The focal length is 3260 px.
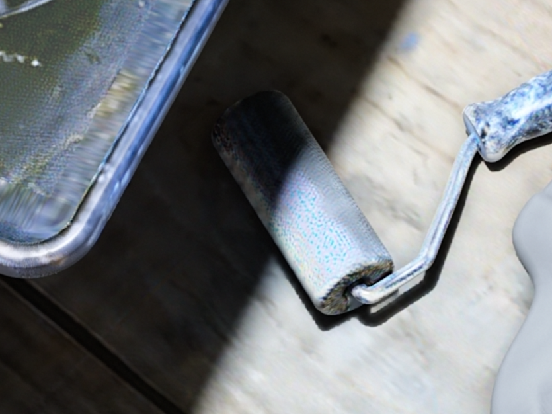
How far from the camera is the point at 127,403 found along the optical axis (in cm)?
125.8

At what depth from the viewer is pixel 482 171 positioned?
1295mm

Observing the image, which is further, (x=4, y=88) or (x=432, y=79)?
(x=432, y=79)

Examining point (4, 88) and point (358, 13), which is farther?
point (358, 13)

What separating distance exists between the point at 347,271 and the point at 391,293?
0.040m

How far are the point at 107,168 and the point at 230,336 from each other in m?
0.229

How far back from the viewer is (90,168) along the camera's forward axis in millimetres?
1108

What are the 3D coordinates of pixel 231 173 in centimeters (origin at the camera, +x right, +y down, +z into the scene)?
(-1.8, -1.3, 130.4)

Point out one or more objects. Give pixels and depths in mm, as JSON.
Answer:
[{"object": "small grey paint roller", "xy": [332, 248], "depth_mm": 1241}]

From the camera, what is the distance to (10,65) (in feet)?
3.708

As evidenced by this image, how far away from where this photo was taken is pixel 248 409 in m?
1.253

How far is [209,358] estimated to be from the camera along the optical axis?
126.5 cm

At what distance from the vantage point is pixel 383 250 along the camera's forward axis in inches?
49.07

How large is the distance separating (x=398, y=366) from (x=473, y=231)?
0.216 feet

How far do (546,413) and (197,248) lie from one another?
160mm

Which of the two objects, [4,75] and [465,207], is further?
[465,207]

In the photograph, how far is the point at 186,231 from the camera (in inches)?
50.90

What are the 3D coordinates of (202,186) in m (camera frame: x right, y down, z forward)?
(-0.029, -0.008, 1.302)
